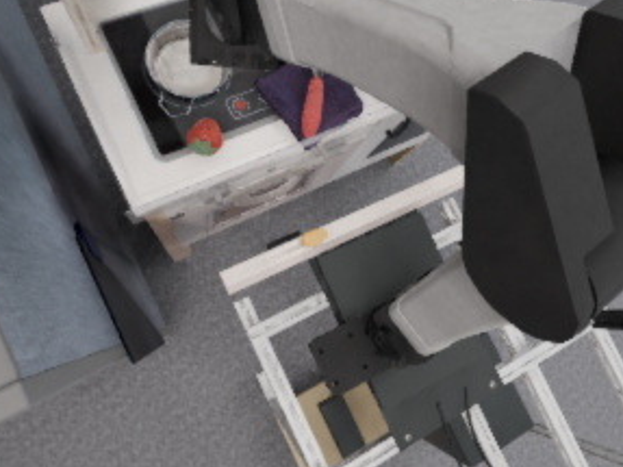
I wonder if the toy oven door located at (x=239, y=198) is further away from the camera than the surface at (x=105, y=7). (yes/no) Answer: Yes
I wonder if the silver metal pot located at (x=174, y=68) is further away from the camera than the surface at (x=582, y=1). (yes/no) Answer: No
I wonder if the purple towel located at (x=285, y=81) is further away from the camera than the surface at (x=283, y=222). (yes/no) Answer: No
I wonder if the surface at (x=585, y=205) is further away from the camera than the surface at (x=244, y=233). (yes/no) Answer: No
Does the surface at (x=148, y=148) fall at a range of less than 82 centimeters from the camera? (yes/no) Answer: Yes
how far is the silver metal pot located at (x=174, y=68) from the surface at (x=313, y=118) in real life
Use cm. Answer: 18.3
Depth to the surface at (x=313, y=118), please. Use cm. Answer: 59.8
What is the distance between the surface at (x=244, y=233) and the toy oven door located at (x=239, y=198), measured point to point? Use cm. Answer: 49.4
